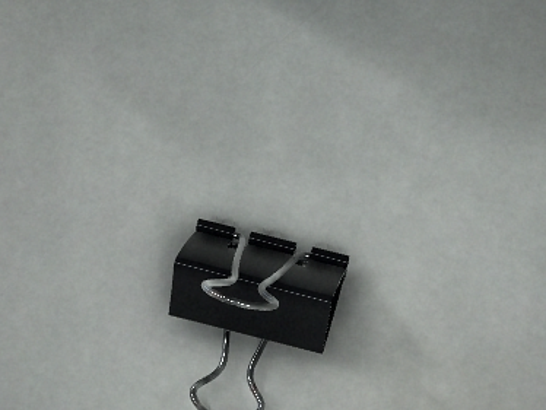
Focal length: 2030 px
> How far off is the point at (88, 359) from whoever took this picture? In centimetres, please. Tell me briefly.
I'd say 41.6cm.
> Between the point at (464, 25) and the small black clip at (276, 289), how far is it? In centimetres, please. Tell me briefly.
8.7cm
> How far from the camera would you say the small black clip at (276, 289) is? In centimetres, please. Tell me briefly.
The camera is 40.5cm from the small black clip at (276, 289).
> Give me the depth of the point at (406, 108). In centimetres, please. Tell me briefly.
The point at (406, 108) sits about 44.5cm away.
> How far back from the lens is the point at (178, 169)? In centimetres, please. Tell me briefly.
Approximately 43.7cm.
> The point at (406, 108) from the point at (2, 137), distance? In centimetres, please. Tell me briefly.
~8.8cm
> From where this photo was taken, how far away is the point at (464, 25)? In centimetres, please. Tell me briefly.
45.5cm.
